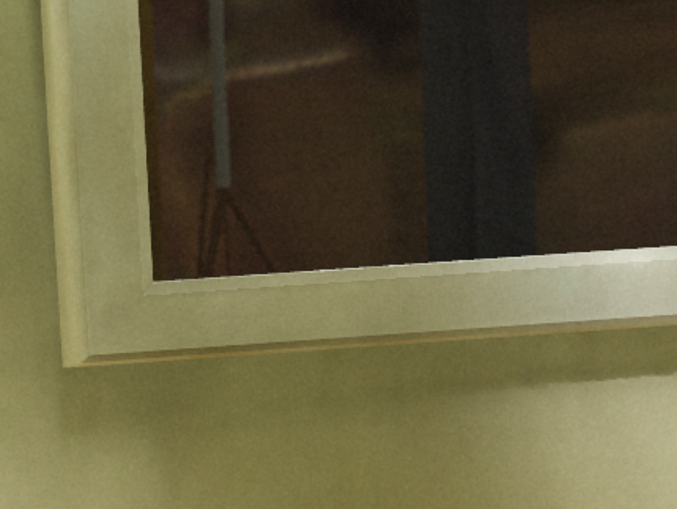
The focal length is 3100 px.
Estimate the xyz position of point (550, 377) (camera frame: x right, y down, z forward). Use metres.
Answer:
(0.102, 0.059, 1.497)

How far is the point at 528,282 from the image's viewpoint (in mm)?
1450

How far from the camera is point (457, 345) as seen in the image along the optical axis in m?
1.491

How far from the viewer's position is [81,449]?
1485 millimetres

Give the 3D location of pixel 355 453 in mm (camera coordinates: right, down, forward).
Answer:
(8, 96, 1496)

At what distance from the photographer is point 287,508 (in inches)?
59.00

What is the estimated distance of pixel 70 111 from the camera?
1411mm

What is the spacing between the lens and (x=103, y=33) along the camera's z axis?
140.4 centimetres

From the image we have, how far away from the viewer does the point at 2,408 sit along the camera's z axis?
1.478m

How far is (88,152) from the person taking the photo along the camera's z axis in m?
1.413

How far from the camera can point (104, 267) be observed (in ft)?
4.672
